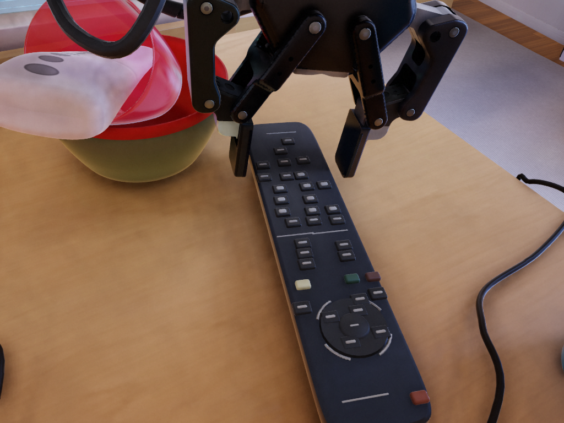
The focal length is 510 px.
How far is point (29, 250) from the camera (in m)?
0.282
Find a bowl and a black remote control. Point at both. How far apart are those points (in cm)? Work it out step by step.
Bowl: pixel (164, 163), depth ≈ 31.0 cm
Black remote control: pixel (347, 306), depth ≈ 23.4 cm
Offset across the image ≈ 12.4 cm
Depth offset = 31.0 - 23.4 = 7.6 cm
Total distance = √(offset across the image² + depth offset²) = √(12.4² + 7.6²) = 14.5 cm
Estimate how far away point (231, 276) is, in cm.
27.9
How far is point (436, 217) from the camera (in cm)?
32.5
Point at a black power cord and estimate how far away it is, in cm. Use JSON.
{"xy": [483, 331], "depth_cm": 24.1}
